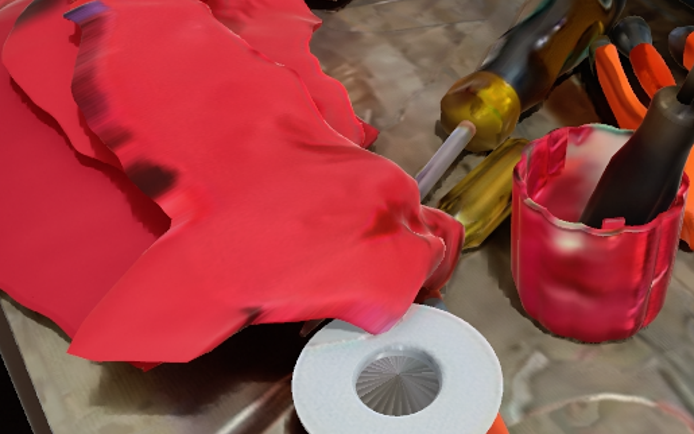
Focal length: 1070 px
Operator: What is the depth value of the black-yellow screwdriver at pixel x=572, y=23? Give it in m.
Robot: roughly 0.416 metres
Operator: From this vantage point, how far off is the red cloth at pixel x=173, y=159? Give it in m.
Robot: roughly 0.315 metres
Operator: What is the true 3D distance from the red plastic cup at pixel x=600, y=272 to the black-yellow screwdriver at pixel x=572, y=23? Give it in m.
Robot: roughly 0.145 metres
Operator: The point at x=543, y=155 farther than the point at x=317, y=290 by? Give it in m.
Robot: roughly 0.053 metres
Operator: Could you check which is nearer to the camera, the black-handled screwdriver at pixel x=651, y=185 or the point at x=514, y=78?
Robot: the black-handled screwdriver at pixel x=651, y=185
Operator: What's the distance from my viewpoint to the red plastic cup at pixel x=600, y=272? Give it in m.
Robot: roughly 0.303 metres
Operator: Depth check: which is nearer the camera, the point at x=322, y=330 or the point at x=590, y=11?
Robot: the point at x=322, y=330
